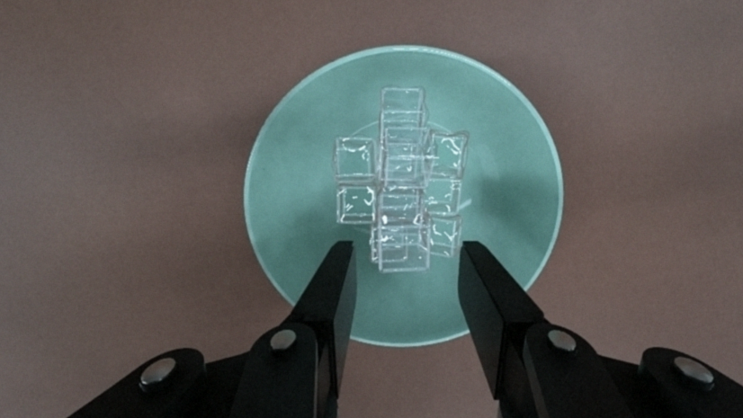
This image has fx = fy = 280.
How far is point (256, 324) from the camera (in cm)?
20.4
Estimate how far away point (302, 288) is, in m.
0.136
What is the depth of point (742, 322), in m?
0.204
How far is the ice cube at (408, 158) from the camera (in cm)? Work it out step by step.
Actual span ~ 2.8 cm
Endpoints: (408, 189), (410, 126)
Span in the image = sqrt((410 - 408)**2 + (189 - 126)**2) = 63 px
Distance = focal length * actual span / span in the image = 280 * 2.8 / 63 = 12.4 cm
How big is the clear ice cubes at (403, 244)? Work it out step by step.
Actual span ~ 2.8 cm
Endpoints: (403, 271), (405, 205)
Span in the image = sqrt((405 - 403)**2 + (271 - 205)**2) = 66 px
